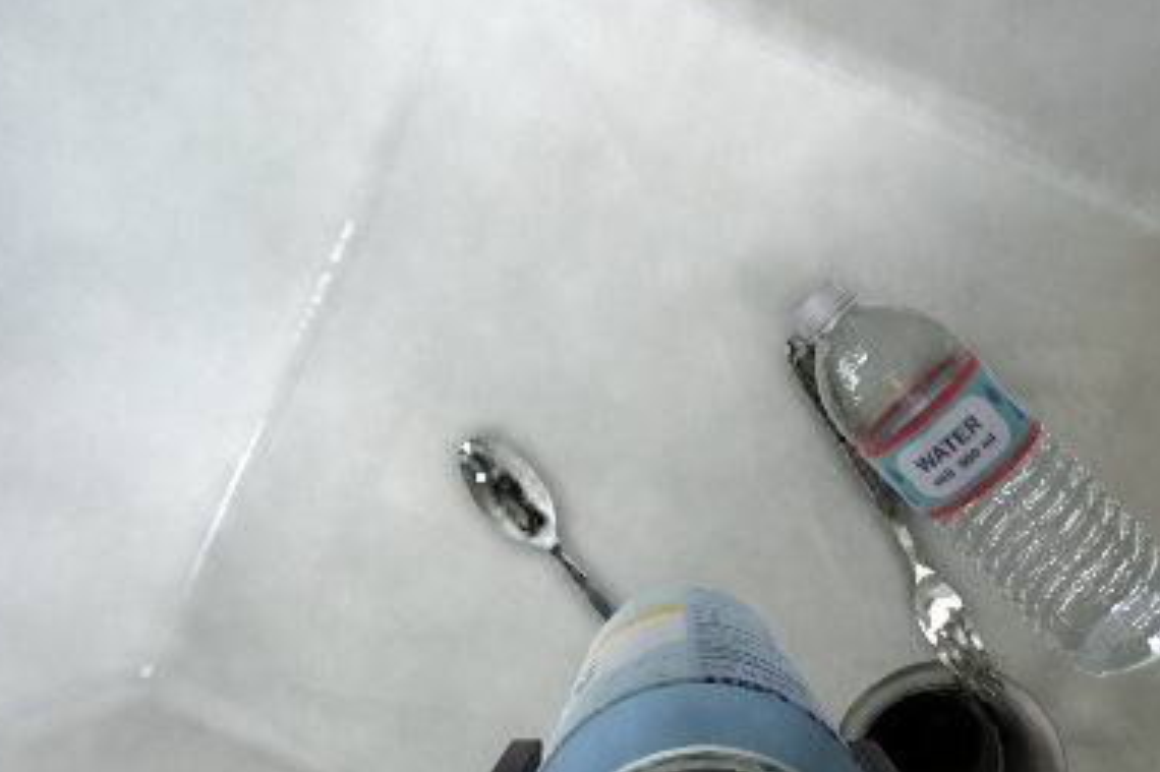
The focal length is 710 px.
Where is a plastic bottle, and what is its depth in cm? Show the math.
Location: (996, 443)
Edge pixels: (945, 536), (1049, 434)
Span in pixels = √((1049 - 945)² + (536 - 434)²) = 146 px
Real span ≈ 5.7 cm
Distance = focal length · real span / span in pixels = 710 · 5.7 / 146 = 27.7 cm
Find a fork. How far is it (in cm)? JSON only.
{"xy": [932, 605], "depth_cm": 33.1}
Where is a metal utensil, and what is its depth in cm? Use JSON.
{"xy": [505, 505], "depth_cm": 32.3}
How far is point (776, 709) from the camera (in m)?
0.123
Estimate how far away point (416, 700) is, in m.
0.325
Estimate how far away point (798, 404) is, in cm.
33.0
